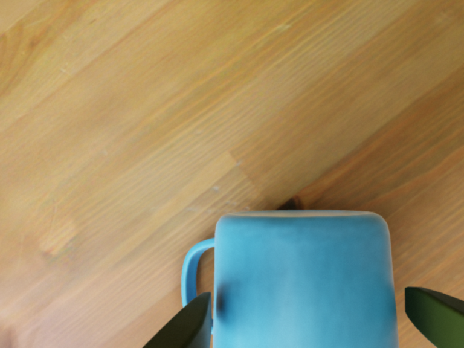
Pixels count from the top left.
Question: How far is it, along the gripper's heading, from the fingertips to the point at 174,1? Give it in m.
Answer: 0.059 metres

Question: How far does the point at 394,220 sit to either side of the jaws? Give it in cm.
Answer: 6.7 centimetres right

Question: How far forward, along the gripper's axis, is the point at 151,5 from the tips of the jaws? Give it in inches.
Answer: 2.3 inches

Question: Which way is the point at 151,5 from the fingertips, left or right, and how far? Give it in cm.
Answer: 8.3 centimetres left

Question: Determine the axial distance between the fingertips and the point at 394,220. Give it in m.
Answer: 0.055 metres

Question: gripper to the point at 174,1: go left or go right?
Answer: Left

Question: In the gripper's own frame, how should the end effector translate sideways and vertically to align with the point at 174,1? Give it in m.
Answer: 0.069 metres left / 0.161 metres up

